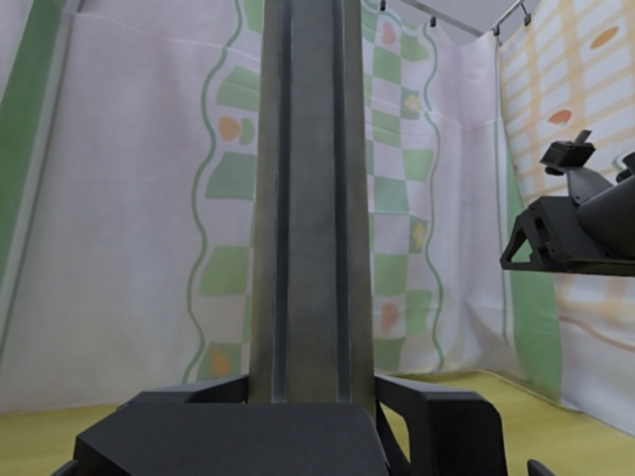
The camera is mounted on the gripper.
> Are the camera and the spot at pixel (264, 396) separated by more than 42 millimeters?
yes
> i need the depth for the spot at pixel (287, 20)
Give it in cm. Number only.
13.3
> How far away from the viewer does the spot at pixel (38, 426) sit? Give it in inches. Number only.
11.2
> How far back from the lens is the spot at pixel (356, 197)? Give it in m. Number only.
0.109
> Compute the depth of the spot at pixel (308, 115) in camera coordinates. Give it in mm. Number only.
115
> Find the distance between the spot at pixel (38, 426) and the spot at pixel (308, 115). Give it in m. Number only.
0.530
